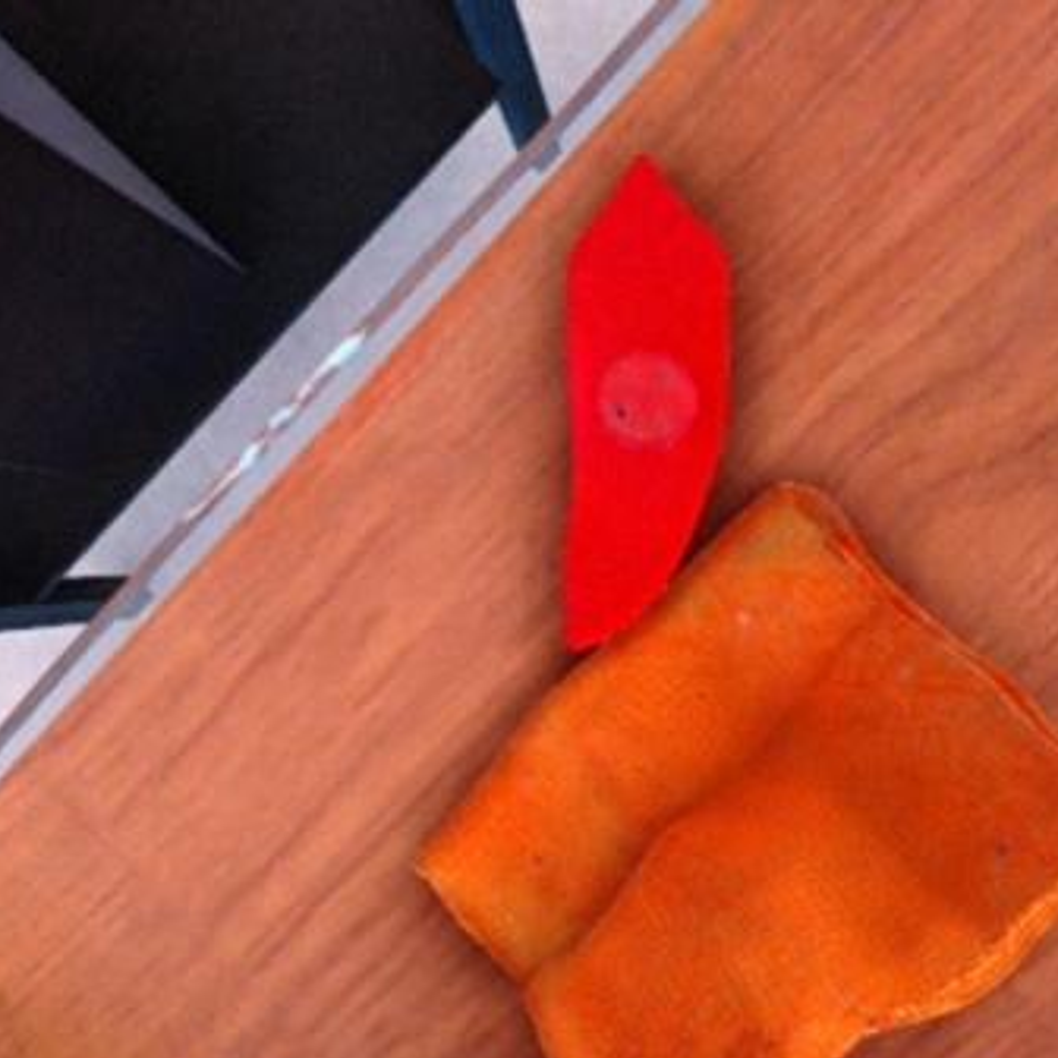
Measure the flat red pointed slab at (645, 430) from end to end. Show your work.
True span ≈ 8.0 cm
Edge pixels: (643, 610), (649, 157)
Span in the image = √((649 − 643)² + (610 − 157)²) = 453 px
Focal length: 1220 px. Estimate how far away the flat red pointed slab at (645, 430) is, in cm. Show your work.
Distance from the camera = focal length × true span / span in the image = 1220 × 8.0 / 453 = 21.5 cm
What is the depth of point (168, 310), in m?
0.701
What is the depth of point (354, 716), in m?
0.244
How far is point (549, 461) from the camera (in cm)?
23.9
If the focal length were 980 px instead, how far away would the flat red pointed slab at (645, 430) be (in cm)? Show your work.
Distance from the camera = focal length × true span / span in the image = 980 × 8.0 / 453 = 17.3 cm
